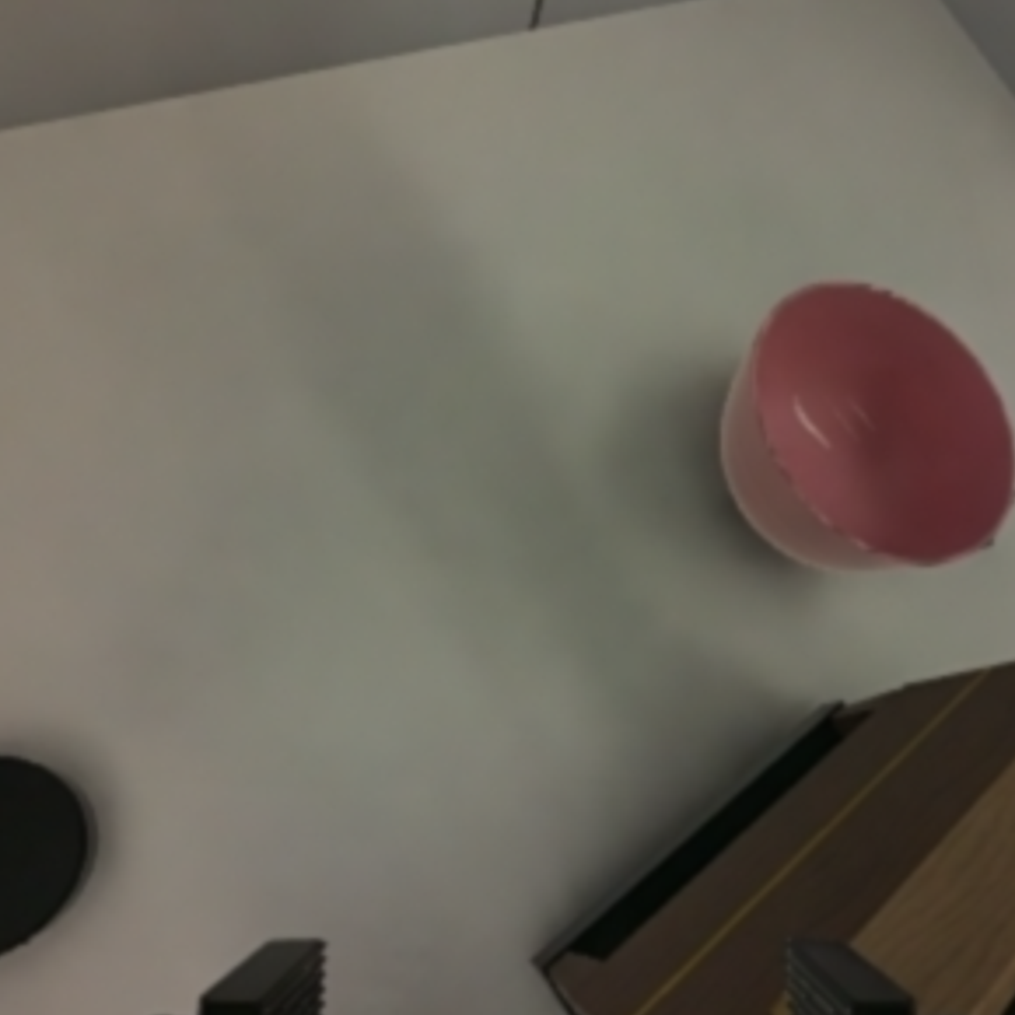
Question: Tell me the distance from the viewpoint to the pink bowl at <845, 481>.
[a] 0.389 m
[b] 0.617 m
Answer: a

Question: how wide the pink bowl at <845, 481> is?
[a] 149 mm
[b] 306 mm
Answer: a

